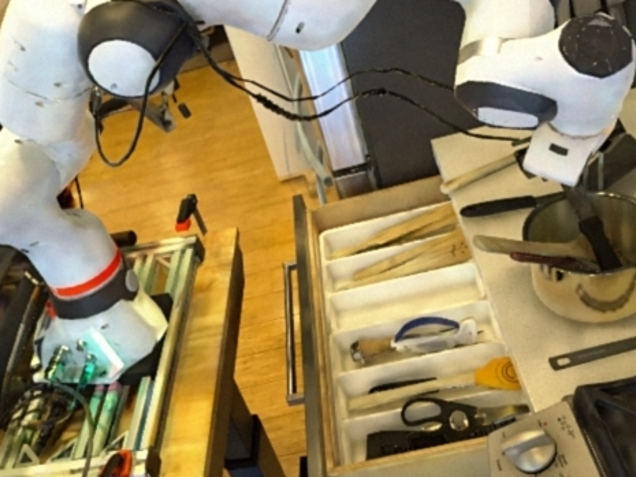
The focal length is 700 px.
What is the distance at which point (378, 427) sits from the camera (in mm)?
1078

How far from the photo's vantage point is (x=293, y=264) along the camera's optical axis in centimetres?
133.6

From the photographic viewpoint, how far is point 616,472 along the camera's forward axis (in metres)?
0.753

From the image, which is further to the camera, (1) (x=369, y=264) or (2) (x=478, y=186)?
(1) (x=369, y=264)

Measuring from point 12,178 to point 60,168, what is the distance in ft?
0.243

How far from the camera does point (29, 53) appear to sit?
711 mm

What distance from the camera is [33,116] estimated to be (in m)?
0.775

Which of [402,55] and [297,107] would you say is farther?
[297,107]

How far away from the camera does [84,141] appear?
0.899 metres

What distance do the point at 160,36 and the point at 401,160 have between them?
841 millimetres

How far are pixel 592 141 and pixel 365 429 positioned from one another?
1.787ft

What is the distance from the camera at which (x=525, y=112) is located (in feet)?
2.404

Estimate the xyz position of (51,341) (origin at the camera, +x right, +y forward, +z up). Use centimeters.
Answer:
(-40.3, 105.3, -15.5)

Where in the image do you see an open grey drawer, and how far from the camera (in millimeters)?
(423,469), 964 millimeters

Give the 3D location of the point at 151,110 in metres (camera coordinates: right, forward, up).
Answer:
(-0.298, 1.232, 0.230)

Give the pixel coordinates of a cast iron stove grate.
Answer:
(587, 417)

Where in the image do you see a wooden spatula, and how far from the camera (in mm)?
[409,226], 1393 mm

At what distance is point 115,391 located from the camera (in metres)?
1.050

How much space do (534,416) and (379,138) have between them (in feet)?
2.247

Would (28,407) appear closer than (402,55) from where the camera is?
Yes
